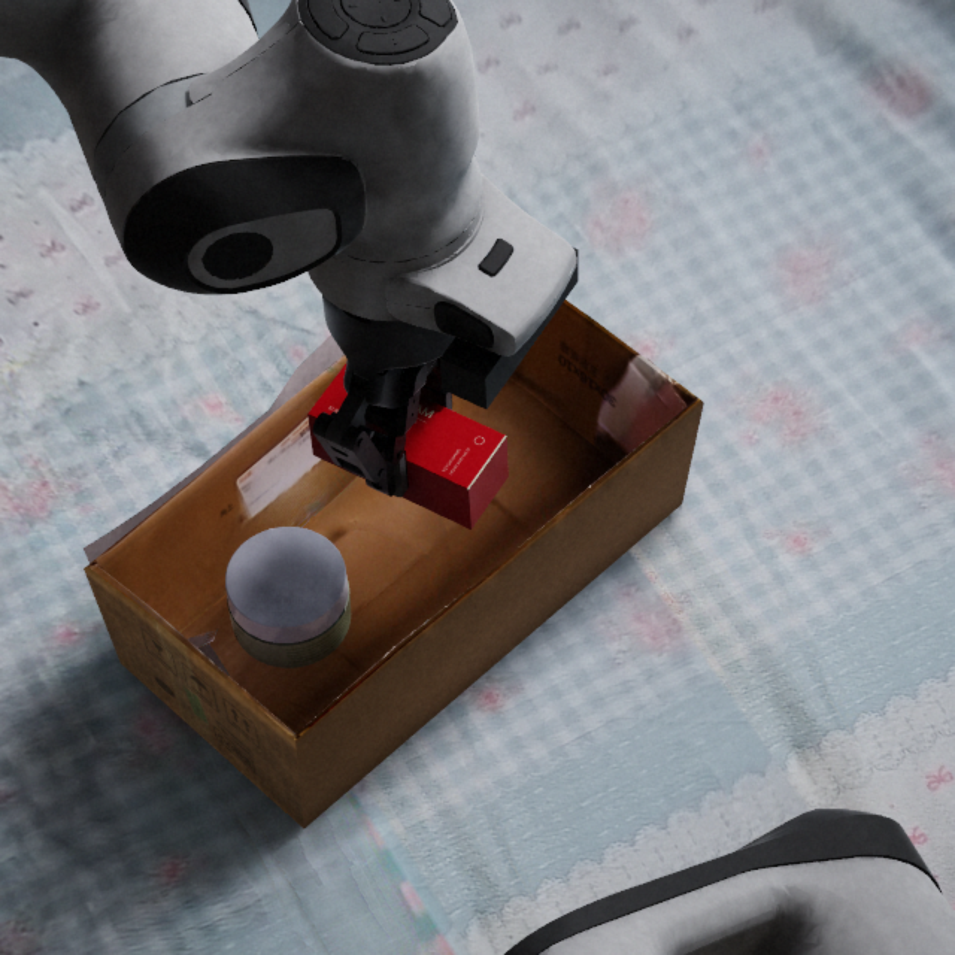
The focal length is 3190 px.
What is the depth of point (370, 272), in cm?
150.3
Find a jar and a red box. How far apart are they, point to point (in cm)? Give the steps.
Jar: pixel (329, 640), depth ≈ 175.7 cm
Red box: pixel (442, 461), depth ≈ 166.4 cm
Offset across the image ≈ 11.7 cm
Depth offset = 175.7 - 166.4 = 9.3 cm
Distance = √(offset across the image² + depth offset²) = √(11.7² + 9.3²) = 14.9 cm
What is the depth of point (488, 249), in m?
1.517
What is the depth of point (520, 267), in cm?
151.7
